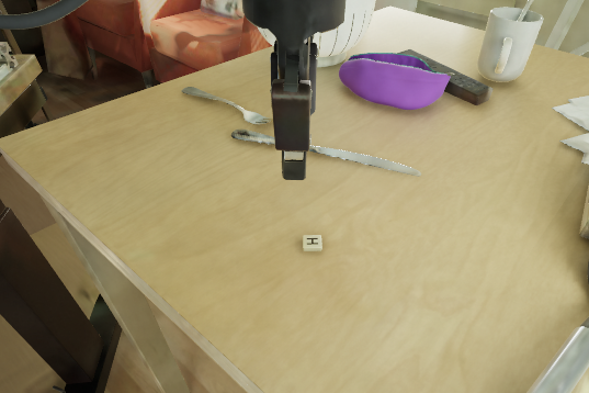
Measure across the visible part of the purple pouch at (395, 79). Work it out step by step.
Actual size ≈ 17.2 cm
Endpoints: (340, 67), (444, 90)
Size in pixels = sqrt((444 - 340)^2 + (90 - 67)^2) = 107 px
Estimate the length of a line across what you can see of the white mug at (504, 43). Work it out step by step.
Actual size ≈ 8.0 cm
Endpoints: (483, 36), (530, 52)
Size in pixels = sqrt((530 - 483)^2 + (52 - 36)^2) = 50 px
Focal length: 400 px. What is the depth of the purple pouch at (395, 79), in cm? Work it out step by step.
Distance from the camera = focal length * actual size / size in pixels = 400 * 17.2 / 107 = 64.3 cm
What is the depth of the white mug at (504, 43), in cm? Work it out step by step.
Distance from the camera = focal length * actual size / size in pixels = 400 * 8.0 / 50 = 64.0 cm
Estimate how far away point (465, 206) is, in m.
0.45
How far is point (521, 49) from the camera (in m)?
0.64
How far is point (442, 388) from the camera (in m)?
0.30
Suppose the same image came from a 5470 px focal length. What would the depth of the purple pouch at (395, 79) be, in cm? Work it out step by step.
Distance from the camera = focal length * actual size / size in pixels = 5470 * 17.2 / 107 = 879.3 cm
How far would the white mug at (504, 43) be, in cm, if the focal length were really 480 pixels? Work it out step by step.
Distance from the camera = focal length * actual size / size in pixels = 480 * 8.0 / 50 = 76.8 cm
